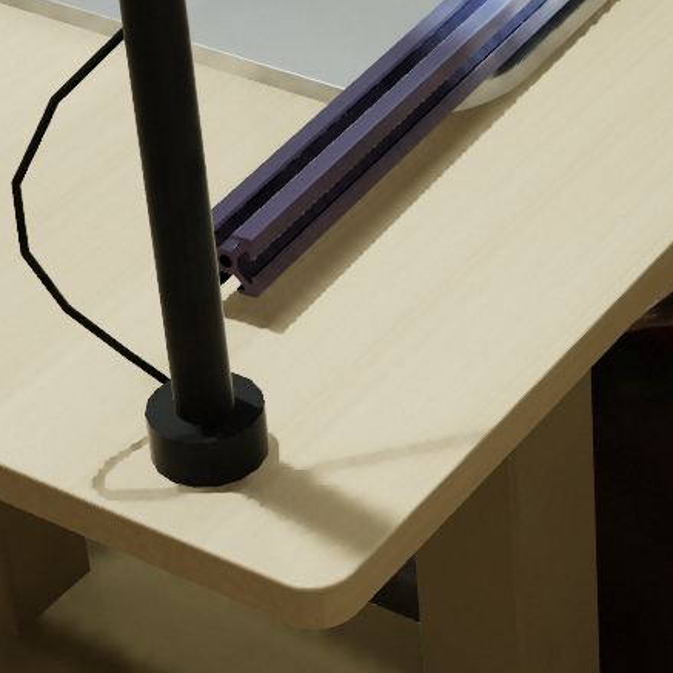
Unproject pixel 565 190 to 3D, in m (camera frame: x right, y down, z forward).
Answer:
(0.103, -0.066, 1.249)

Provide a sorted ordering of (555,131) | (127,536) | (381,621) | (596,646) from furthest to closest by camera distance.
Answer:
(381,621) > (596,646) > (555,131) > (127,536)

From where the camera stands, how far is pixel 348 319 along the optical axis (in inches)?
46.50

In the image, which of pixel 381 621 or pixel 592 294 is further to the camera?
pixel 381 621

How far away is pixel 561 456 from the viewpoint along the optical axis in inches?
58.00

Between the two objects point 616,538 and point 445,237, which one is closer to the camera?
point 445,237

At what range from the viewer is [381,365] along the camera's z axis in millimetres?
1153

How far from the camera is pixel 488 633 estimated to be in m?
1.515

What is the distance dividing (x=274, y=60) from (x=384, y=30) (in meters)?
0.058

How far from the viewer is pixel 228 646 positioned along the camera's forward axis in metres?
1.789

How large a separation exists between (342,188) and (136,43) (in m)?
0.242

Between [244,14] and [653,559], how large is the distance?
0.472 m

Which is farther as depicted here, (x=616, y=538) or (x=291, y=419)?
(x=616, y=538)

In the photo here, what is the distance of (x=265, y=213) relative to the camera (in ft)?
3.839

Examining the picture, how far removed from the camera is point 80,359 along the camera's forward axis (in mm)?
1173

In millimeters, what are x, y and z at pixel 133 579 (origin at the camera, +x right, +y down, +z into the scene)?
(-136, 163, 1849)

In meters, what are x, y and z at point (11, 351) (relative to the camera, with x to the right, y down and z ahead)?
(-0.139, 0.007, 1.181)

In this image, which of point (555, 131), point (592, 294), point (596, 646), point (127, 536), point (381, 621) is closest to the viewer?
point (127, 536)

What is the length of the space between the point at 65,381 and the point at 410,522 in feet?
0.570

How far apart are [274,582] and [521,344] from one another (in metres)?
0.172

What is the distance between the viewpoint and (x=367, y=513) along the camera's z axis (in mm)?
1076

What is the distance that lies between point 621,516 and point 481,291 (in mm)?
524

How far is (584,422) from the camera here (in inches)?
58.43
